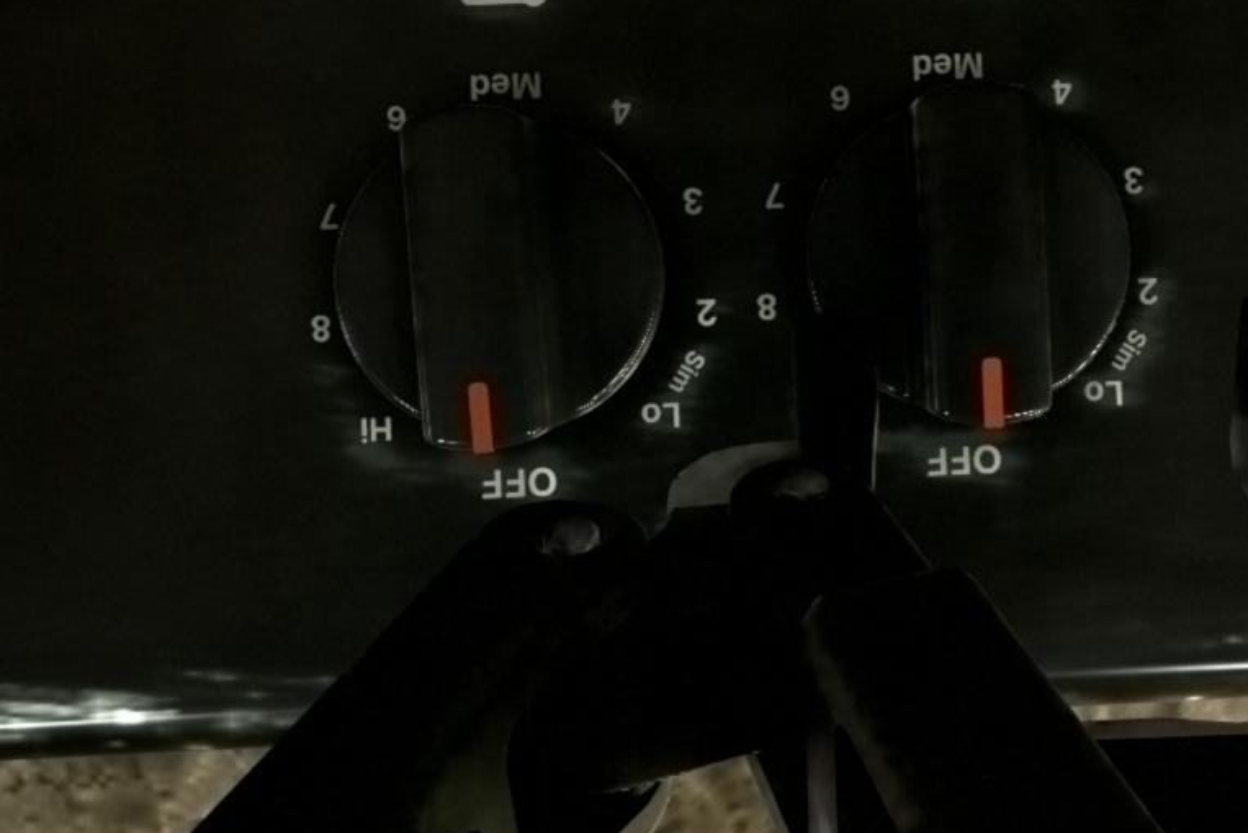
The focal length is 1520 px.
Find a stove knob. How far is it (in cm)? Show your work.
Position in the image: (439, 259)
Opposite edges: (356, 197), (634, 370)
Span in the image = √((634 - 356)² + (370 - 197)²) = 327 px
Real span ≈ 5.0 cm
Distance = focal length × real span / span in the image = 1520 × 5.0 / 327 = 23.2 cm
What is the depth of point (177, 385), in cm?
24.6
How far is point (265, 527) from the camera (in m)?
0.245
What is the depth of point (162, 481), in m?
0.245
